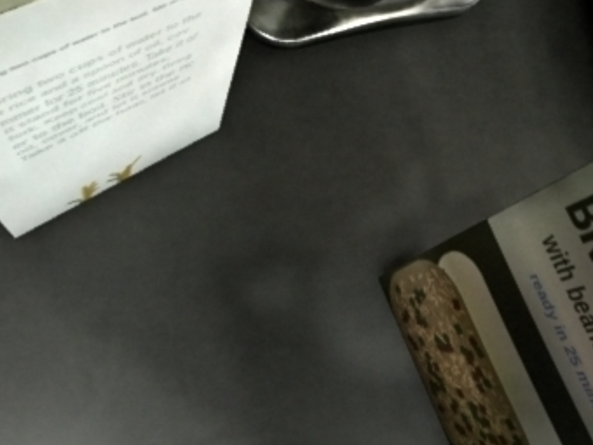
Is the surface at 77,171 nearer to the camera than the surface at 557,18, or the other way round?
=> the surface at 77,171
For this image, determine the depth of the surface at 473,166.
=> about 347 mm
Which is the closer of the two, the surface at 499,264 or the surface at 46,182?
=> the surface at 499,264
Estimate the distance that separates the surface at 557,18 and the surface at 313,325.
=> about 266 mm
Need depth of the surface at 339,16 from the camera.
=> about 334 mm
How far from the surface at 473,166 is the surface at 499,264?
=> about 146 mm
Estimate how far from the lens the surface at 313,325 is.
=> about 300 mm
